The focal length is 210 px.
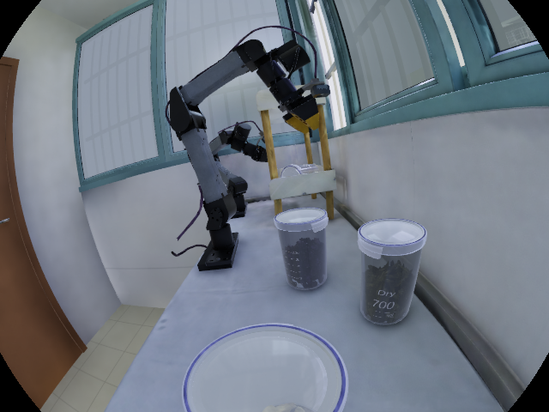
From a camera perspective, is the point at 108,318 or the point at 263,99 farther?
the point at 108,318

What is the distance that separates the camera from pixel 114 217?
1306 millimetres

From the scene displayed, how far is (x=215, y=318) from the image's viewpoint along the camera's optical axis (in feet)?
1.111

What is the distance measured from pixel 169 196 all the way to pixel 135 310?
3.715 feet

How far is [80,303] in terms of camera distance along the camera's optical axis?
1041 millimetres

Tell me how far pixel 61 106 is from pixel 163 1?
45.05 inches

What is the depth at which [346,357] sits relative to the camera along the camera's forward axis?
0.735 ft

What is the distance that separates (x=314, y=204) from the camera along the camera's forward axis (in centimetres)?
99.9

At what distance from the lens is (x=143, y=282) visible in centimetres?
143.9

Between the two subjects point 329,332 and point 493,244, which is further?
point 329,332

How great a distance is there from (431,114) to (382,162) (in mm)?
191

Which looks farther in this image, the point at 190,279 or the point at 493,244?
the point at 190,279

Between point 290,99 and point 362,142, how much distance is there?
0.243 m

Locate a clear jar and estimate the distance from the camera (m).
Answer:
(389, 306), 0.247 m

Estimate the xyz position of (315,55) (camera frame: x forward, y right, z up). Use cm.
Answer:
(42.1, 9.8, 36.2)

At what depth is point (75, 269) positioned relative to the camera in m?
1.086

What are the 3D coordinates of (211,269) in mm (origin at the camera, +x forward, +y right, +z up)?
(520, -162, -162)

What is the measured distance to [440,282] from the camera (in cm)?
26.2
